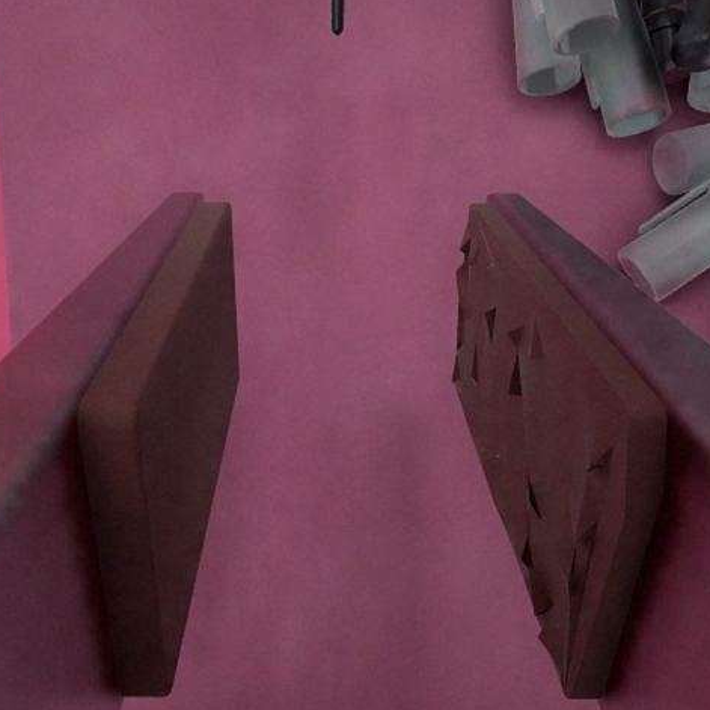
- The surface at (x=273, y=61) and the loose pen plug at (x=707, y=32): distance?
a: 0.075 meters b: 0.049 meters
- a
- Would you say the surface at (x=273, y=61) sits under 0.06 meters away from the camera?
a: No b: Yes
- a
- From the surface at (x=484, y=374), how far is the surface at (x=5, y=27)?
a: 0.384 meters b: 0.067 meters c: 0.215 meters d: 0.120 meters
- d
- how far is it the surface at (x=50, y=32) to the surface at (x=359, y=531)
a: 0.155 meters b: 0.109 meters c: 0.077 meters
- b
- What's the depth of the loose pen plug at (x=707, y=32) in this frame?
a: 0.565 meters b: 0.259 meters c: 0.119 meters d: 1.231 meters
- c
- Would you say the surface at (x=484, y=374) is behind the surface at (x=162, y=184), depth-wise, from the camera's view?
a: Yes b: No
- b
